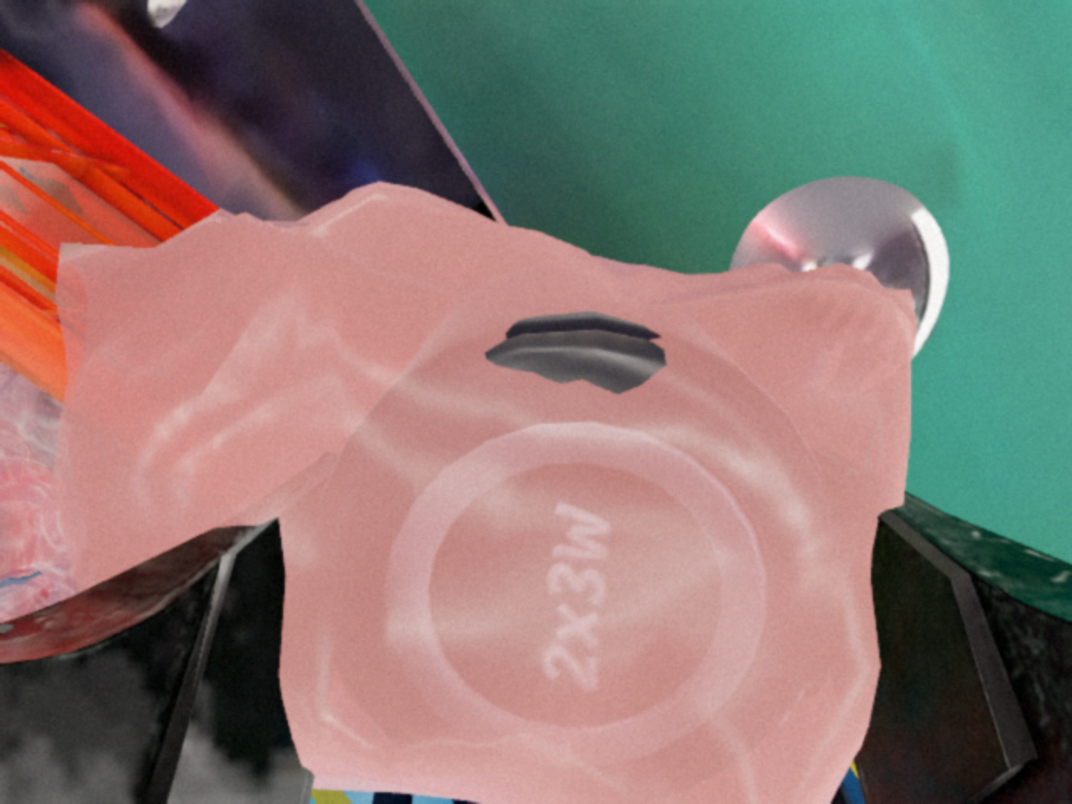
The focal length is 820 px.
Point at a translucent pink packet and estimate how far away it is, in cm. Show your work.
Pixel: (716, 499)
Edges: (55, 459), (875, 531)
Size in the image = sqrt((875 - 55)^2 + (531 - 459)^2) = 823 px
Actual size ≈ 10.4 cm
Distance = focal length * actual size / size in the image = 820 * 10.4 / 823 = 10.4 cm
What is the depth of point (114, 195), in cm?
54.5
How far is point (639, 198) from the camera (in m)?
0.347
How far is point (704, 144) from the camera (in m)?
0.341
